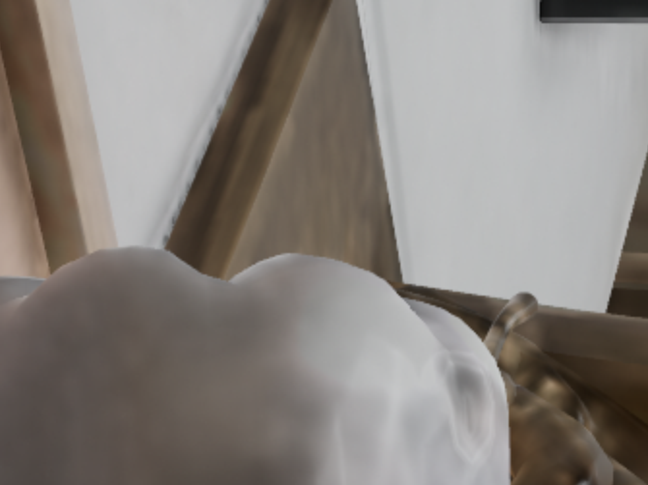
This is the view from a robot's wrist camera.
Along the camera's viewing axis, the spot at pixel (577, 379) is 76.7 centimeters out.
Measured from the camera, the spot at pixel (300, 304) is 16.6 centimeters away.
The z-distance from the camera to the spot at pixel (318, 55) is 71.6 centimeters.
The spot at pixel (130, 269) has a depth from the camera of 16.6 centimeters.
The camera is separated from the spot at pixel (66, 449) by 15.9 centimeters.
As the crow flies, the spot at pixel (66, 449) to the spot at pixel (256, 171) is 50.5 centimeters.
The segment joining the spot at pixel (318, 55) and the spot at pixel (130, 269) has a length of 55.5 centimeters.
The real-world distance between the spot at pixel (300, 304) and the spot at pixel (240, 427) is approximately 1.3 centimeters.
